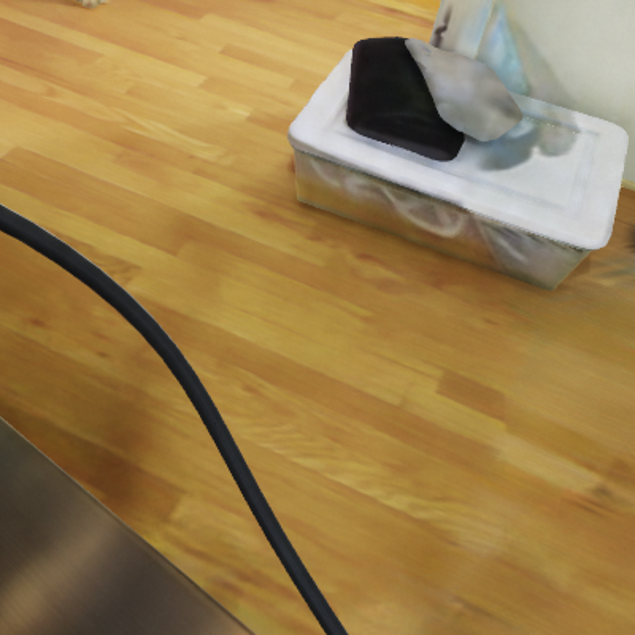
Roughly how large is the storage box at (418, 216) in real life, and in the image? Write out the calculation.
Physical span ≈ 50.7 cm
Edge pixels: (295, 174), (572, 270)
Span in the image = √((572 − 295)² + (270 − 174)²) = 293 px
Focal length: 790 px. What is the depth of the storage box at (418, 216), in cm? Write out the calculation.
Distance from the camera = focal length × physical span / span in the image = 790 × 50.7 / 293 = 136.7 cm
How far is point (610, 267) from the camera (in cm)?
146.0
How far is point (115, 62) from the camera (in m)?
1.793
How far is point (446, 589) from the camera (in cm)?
98.8
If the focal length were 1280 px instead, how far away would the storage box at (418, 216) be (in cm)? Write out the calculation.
Distance from the camera = focal length × physical span / span in the image = 1280 × 50.7 / 293 = 221.5 cm
